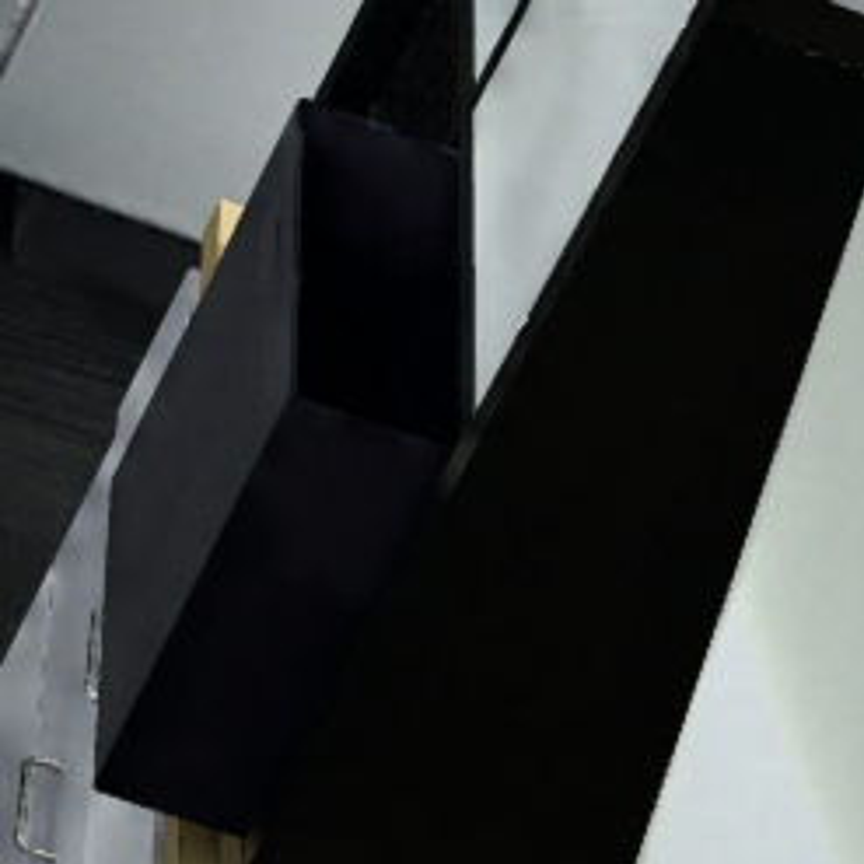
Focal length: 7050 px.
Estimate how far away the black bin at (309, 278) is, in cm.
458.1
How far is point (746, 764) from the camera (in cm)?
344.6
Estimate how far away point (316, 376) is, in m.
4.597
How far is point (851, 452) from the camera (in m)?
3.462
